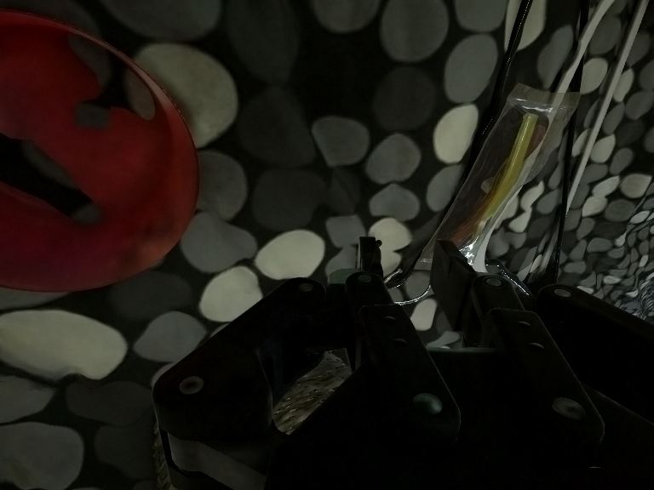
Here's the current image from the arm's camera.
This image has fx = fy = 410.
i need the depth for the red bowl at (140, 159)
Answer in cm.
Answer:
Looks like 21.7 centimetres.
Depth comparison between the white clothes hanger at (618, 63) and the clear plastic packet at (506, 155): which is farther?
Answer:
The white clothes hanger is further.
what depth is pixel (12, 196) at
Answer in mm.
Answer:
205 millimetres from the camera.
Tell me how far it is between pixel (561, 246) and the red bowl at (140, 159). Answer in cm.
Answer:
The distance is about 45.7 centimetres.
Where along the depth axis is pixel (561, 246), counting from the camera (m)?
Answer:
That's 0.476 metres.
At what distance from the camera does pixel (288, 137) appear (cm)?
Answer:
Roughly 23.9 centimetres from the viewpoint.
